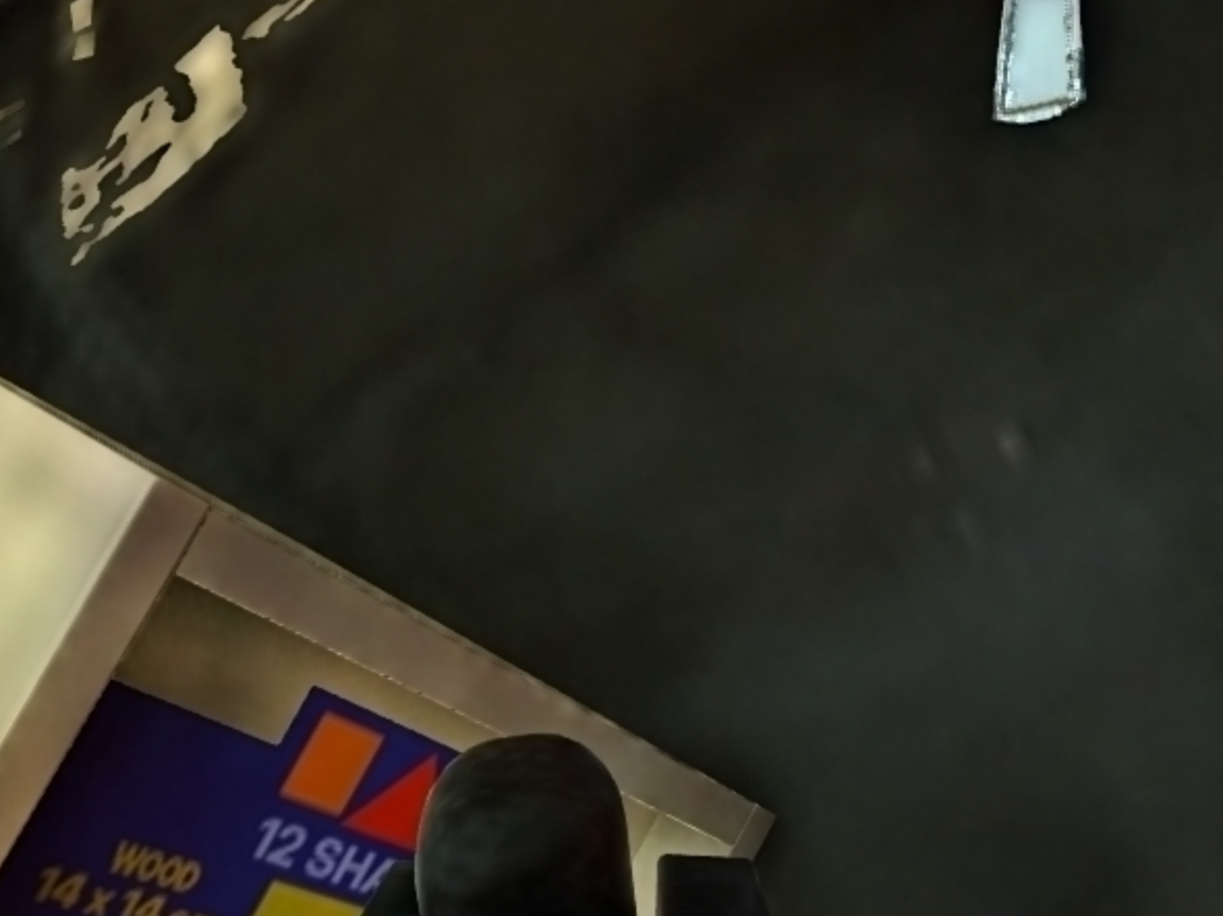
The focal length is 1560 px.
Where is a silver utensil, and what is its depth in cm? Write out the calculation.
Location: (1049, 71)
Edge pixels: (999, 41), (1084, 41)
Span in the image = 1084 − 999 = 85 px
Physical span ≈ 1.6 cm
Depth = focal length × physical span ÷ span in the image = 1560 × 1.6 ÷ 85 = 29.4 cm
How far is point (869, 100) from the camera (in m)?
0.313
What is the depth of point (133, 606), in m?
0.161
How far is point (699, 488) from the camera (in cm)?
30.0
